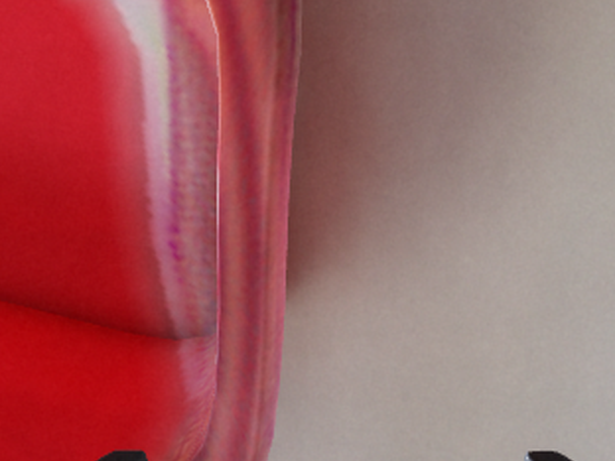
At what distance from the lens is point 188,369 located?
0.737ft

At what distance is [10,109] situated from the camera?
223mm

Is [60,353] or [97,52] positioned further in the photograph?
[60,353]

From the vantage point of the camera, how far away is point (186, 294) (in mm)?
230

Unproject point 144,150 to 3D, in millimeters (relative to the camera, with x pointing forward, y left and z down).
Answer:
(218, 37, -18)

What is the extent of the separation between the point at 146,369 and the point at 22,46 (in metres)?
0.080

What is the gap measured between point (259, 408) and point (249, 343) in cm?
1.4

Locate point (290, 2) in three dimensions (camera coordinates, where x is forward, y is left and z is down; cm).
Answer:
(15.0, 0.3, -3.6)

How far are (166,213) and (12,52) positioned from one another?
0.050 meters

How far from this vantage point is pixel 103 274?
0.768 feet

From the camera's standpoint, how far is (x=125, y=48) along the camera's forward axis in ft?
0.687

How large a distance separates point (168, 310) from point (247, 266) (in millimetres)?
70

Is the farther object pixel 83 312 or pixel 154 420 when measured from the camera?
pixel 83 312

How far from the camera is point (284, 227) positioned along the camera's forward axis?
6.66 inches

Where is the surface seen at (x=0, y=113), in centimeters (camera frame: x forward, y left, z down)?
(22.4, 7.2, -2.8)

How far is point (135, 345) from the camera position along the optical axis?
23.5cm

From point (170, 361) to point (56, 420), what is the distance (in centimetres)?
2.9

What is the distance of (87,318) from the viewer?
0.240 m

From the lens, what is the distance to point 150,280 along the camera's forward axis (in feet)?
0.758
